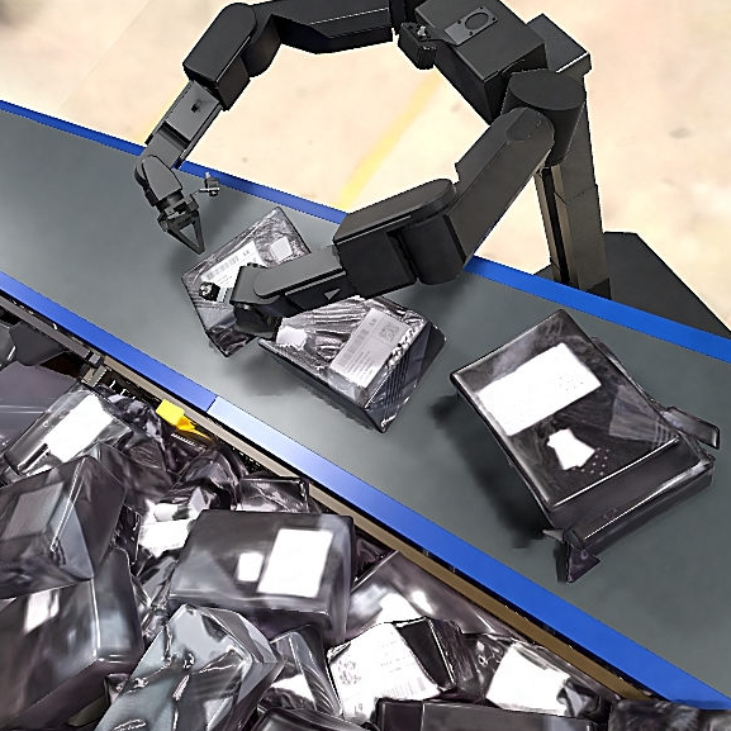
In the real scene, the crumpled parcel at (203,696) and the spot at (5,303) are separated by 1.692 m, point to point.
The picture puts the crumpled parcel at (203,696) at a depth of 0.867 m.
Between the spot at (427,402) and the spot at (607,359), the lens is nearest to the spot at (607,359).
